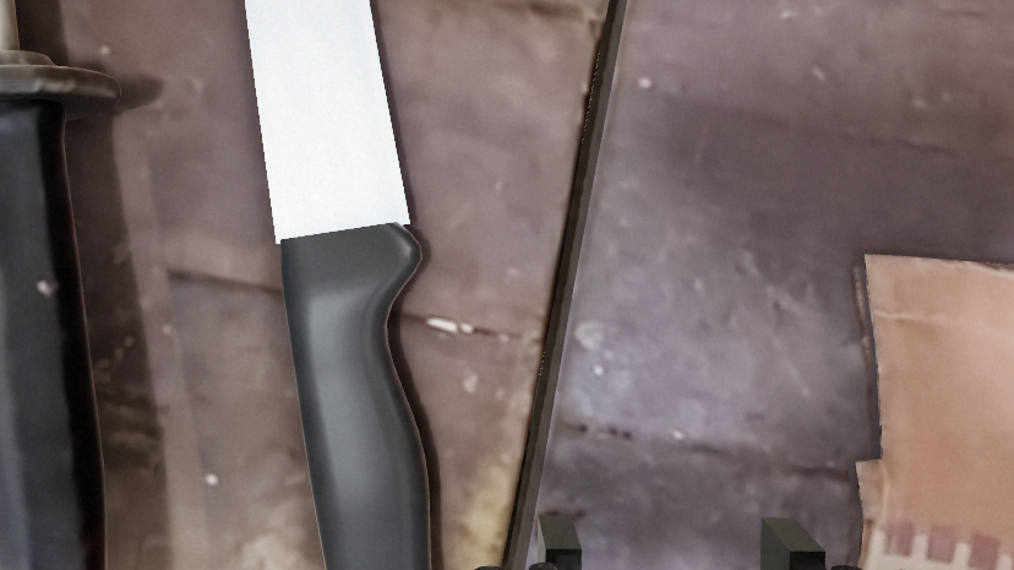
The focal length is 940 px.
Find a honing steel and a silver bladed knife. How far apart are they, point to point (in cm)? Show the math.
Honing steel: pixel (25, 461), depth: about 19.7 cm
Silver bladed knife: pixel (321, 212), depth: about 23.1 cm
Difference across the image: about 7.6 cm
Depth difference = 23.1 - 19.7 = 3.4 cm
Total distance = sqrt(difference across the image^2 + depth difference^2) = sqrt(7.6^2 + 3.4^2) = 8.3 cm
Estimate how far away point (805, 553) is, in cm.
18.0
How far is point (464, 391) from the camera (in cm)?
23.8
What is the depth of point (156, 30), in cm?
23.8
